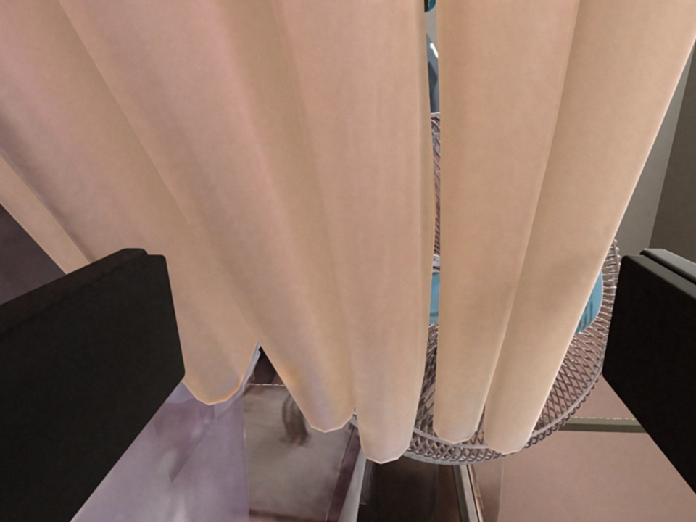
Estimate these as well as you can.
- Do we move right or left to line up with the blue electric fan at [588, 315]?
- right
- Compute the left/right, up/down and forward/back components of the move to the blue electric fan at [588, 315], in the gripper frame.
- 6.6 in right, 5.2 in down and 10.9 in forward
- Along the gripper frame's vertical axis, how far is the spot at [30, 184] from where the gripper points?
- 0.8 in up
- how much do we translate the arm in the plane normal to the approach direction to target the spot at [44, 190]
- 2.5 in left and 0.7 in up
